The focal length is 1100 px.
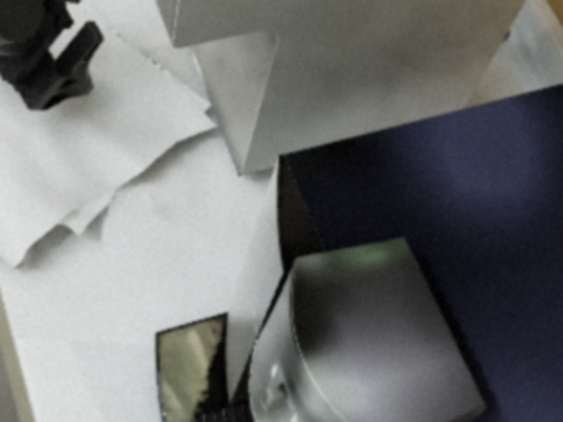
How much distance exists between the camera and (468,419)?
2.121 ft

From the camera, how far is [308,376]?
24.61 inches

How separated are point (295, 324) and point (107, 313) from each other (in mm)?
383

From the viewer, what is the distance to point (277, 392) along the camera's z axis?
26.51 inches

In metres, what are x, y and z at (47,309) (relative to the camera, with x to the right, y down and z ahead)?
(-0.208, 0.088, 0.975)

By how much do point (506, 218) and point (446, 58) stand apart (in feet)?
0.994

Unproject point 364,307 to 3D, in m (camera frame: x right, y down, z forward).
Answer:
(0.048, 0.056, 0.650)

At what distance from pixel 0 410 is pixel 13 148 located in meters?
0.902

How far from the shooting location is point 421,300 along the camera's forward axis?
0.659 m

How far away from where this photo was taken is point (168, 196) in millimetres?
1046

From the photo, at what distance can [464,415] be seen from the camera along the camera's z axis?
0.631 metres

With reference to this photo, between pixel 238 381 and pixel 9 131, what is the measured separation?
328 millimetres

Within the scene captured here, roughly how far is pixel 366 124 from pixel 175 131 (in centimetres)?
18.3

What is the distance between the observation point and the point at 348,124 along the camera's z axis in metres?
1.038

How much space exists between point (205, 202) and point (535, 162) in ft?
1.275

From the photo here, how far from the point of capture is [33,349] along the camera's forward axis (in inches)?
37.65

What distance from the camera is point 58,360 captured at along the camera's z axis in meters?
0.956

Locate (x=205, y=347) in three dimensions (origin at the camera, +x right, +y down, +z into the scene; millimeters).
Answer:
(-64, 115, 939)
